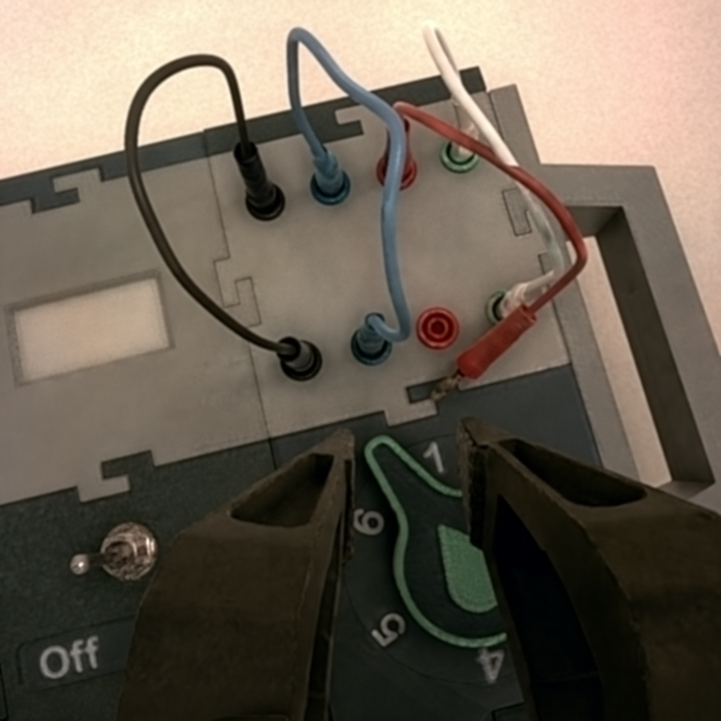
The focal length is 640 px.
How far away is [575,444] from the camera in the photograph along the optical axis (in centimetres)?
20.2

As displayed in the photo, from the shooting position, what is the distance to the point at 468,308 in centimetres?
20.9

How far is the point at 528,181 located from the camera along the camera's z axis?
5.07 inches

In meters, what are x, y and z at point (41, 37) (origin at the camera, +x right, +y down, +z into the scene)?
(-0.162, -0.164, 0.326)

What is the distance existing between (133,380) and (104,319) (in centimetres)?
2.4

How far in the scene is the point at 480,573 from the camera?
176mm

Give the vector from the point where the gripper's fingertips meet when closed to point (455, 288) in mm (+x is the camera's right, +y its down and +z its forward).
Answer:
(21, -48, 66)

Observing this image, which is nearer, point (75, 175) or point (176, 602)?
point (176, 602)

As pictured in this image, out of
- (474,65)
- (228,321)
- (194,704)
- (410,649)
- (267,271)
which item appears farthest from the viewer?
(474,65)

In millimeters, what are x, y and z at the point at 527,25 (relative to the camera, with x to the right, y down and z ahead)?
(84, -169, 323)

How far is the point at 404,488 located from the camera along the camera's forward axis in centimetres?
18.2

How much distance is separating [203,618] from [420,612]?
114 millimetres

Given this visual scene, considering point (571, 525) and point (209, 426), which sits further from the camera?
point (209, 426)

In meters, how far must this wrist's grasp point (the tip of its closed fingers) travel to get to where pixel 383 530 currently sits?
0.061

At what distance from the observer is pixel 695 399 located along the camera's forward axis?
0.203 meters

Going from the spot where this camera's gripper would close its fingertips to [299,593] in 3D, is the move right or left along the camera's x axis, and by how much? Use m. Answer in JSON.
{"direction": "left", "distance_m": 0.018}

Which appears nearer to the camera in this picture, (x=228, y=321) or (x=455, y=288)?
(x=228, y=321)

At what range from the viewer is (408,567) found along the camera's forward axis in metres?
0.178

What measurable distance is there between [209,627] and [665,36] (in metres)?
0.356

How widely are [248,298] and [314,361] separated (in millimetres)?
31

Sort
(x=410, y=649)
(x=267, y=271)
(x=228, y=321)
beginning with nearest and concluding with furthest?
(x=228, y=321)
(x=410, y=649)
(x=267, y=271)

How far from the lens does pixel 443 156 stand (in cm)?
21.6

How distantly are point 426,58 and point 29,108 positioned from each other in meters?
0.200

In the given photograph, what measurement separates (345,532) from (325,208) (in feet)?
0.397

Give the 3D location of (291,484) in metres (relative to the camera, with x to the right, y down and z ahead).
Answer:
(-0.013, 0.023, 0.117)

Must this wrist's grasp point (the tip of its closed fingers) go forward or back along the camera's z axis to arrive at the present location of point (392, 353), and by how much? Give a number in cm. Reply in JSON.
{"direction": "forward", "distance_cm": 6.3}

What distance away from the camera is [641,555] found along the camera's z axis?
0.254 ft
